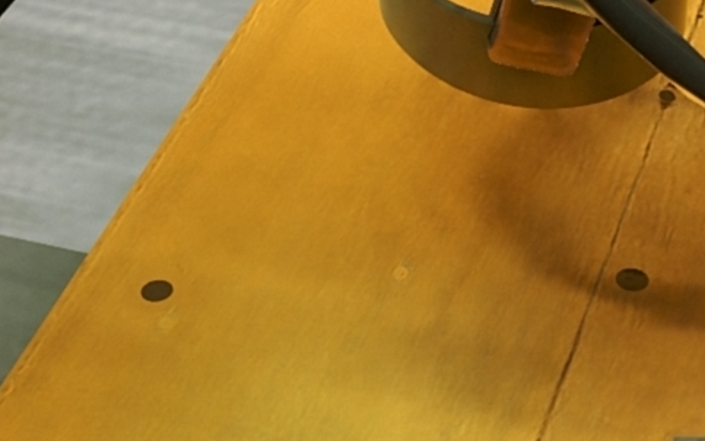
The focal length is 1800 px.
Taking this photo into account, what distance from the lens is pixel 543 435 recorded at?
45.4 cm

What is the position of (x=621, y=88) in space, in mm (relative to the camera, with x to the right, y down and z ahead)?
(67, -33, 446)

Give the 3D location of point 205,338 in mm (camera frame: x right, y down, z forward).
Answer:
(-40, 32, 489)

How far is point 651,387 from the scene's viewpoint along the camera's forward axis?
462 mm

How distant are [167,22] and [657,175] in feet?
5.03

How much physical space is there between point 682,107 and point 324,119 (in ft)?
0.36

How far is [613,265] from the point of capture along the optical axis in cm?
49.4

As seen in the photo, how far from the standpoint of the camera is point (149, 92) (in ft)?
6.31

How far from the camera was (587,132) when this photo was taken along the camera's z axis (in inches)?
21.03

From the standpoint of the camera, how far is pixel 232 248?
1.683 feet

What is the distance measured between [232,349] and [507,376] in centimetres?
7.4

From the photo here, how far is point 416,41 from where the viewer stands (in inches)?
17.69

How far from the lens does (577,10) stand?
0.40m

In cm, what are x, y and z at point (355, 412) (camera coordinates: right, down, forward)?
(0.1, 4.9, 46.6)

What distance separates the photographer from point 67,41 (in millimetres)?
1999
